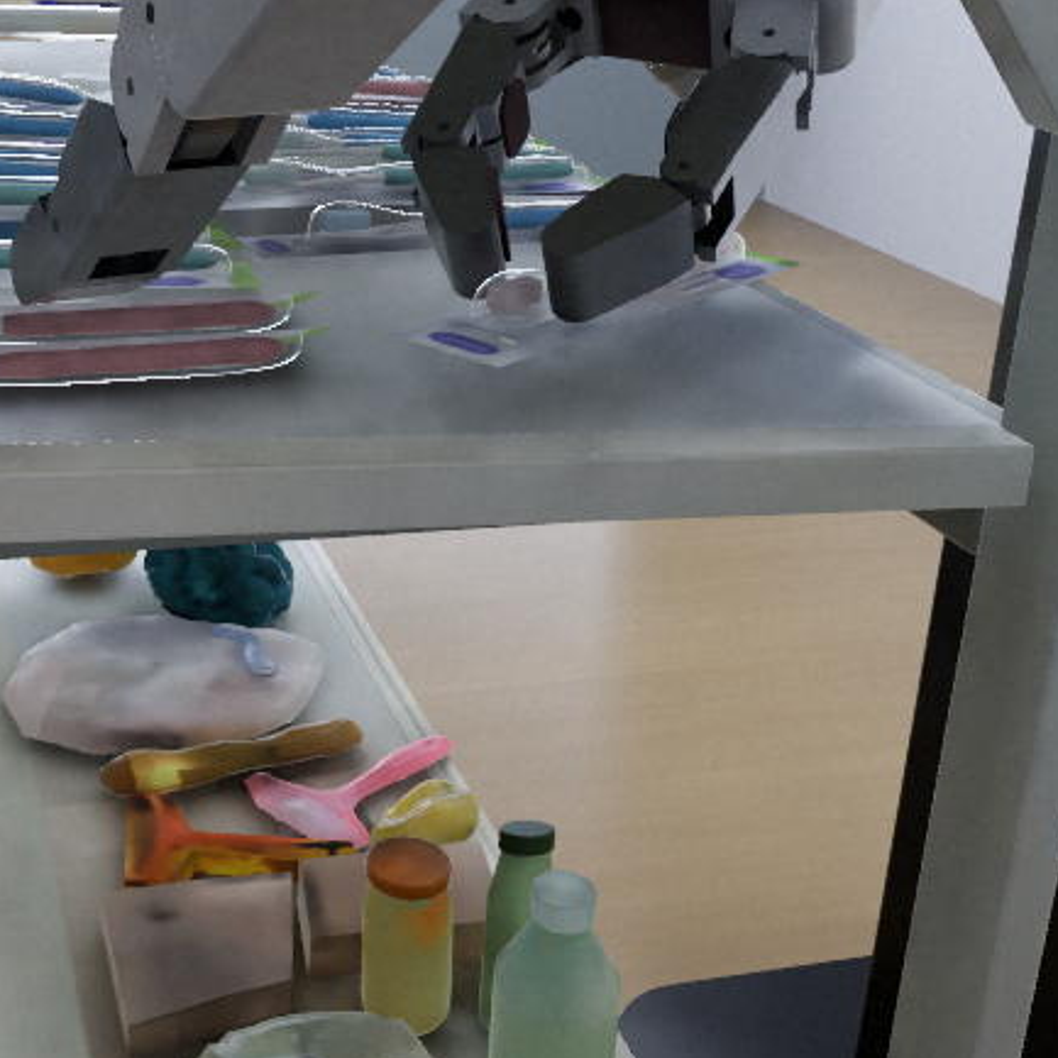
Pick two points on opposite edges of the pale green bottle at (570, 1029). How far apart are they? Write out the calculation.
Real size: about 6.6 cm
Endpoints: (491, 1024), (617, 1032)
Size in the image = sqrt((617 - 491)^2 + (1032 - 1024)^2) = 126 px
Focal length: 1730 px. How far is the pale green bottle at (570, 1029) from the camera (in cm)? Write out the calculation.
Distance from the camera = focal length * real size / size in the image = 1730 * 6.6 / 126 = 90.6 cm
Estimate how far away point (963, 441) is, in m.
0.57
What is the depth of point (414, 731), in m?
1.35
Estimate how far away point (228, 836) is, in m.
1.17
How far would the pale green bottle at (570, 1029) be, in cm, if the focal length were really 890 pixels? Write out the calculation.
Distance from the camera = focal length * real size / size in the image = 890 * 6.6 / 126 = 46.6 cm
